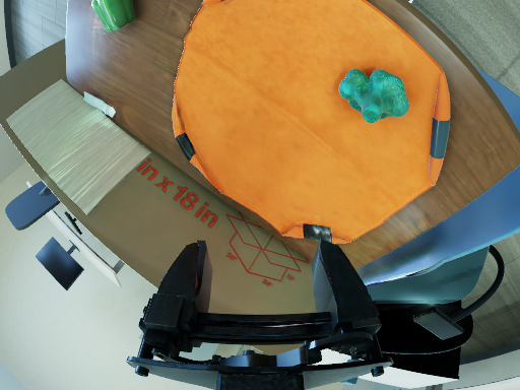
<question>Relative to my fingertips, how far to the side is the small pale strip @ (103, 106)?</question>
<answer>0.278 m left</answer>
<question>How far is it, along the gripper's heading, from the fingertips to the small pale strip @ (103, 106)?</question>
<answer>0.293 m</answer>
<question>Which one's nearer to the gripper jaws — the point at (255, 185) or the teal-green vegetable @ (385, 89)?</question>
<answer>The teal-green vegetable @ (385, 89)</answer>
